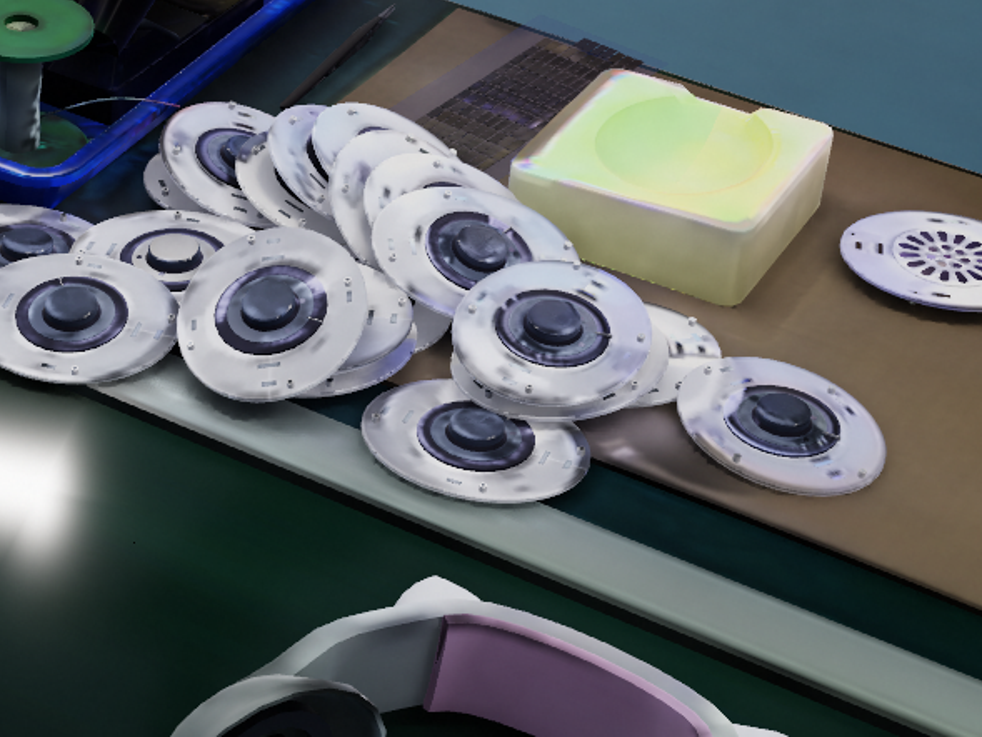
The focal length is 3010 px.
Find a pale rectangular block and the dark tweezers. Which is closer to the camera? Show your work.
Pale rectangular block: pixel (601, 167), depth ~ 141.3 cm
Dark tweezers: pixel (329, 65), depth ~ 156.3 cm
Depths: 141.3 < 156.3
Closer: pale rectangular block
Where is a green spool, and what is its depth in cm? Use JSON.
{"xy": [27, 20], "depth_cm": 144.9}
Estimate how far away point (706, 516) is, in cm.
125.6
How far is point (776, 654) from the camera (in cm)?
117.6
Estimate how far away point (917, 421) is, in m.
1.316
